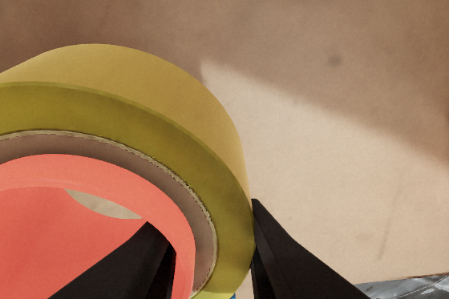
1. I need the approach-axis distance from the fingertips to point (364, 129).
0.091 meters
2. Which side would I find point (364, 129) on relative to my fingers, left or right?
Right
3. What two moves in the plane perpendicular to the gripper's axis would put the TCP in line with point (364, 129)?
0.102 meters to the right, 0.011 meters down
